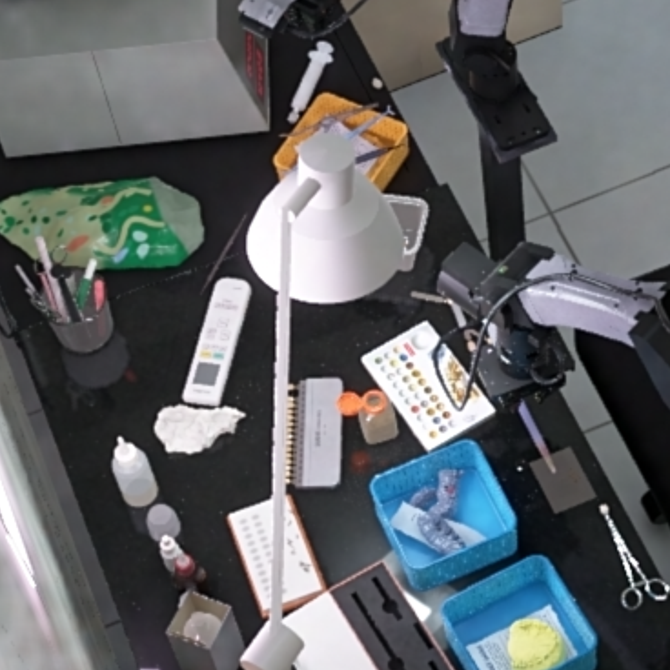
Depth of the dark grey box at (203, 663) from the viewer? The dark grey box at (203, 663) is at a depth of 7.8 ft.
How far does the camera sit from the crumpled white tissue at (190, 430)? Relative to the camera, the crumpled white tissue at (190, 430) sits at a depth of 8.5 ft.
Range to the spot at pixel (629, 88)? The distance between the lens and the spot at pixel (629, 88) is 12.3 ft.
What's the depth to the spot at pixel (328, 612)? The z-distance from the camera to the spot at pixel (328, 612) is 8.0 ft.
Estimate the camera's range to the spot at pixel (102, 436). The camera's distance to the spot at pixel (102, 436) comes out to 8.6 ft.
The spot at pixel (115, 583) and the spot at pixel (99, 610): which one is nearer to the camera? Comparing how far the spot at pixel (115, 583) and the spot at pixel (99, 610) are from the camera, the nearer is the spot at pixel (115, 583).
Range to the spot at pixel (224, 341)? From the lens, the spot at pixel (224, 341) is about 8.7 ft away.
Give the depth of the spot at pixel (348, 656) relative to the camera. In camera coordinates, the spot at pixel (348, 656) has a depth of 7.9 ft.
